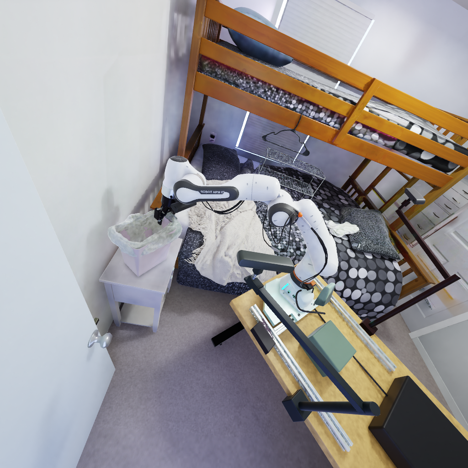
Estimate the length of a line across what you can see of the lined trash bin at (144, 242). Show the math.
Physical size: about 31.5 cm
Opposite edges: (121, 253), (177, 218)
Size in pixels = sqrt((177 - 121)^2 + (253 - 218)^2) = 66 px
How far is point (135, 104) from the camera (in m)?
0.926
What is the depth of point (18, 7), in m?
0.368
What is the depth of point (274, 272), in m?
1.476
